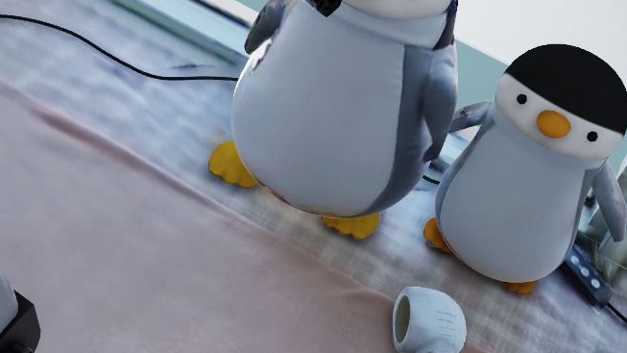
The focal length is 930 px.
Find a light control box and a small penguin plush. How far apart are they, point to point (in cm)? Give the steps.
Light control box: at (583, 271), depth ~ 90.0 cm
Small penguin plush: at (518, 139), depth ~ 79.7 cm
Difference across the image ~ 15.7 cm
Depth difference = 90.0 - 79.7 = 10.3 cm
Total distance = sqrt(difference across the image**2 + depth difference**2) = sqrt(15.7**2 + 10.3**2) = 18.8 cm
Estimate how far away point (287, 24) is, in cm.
81.9
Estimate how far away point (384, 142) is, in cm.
81.4
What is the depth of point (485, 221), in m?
0.833
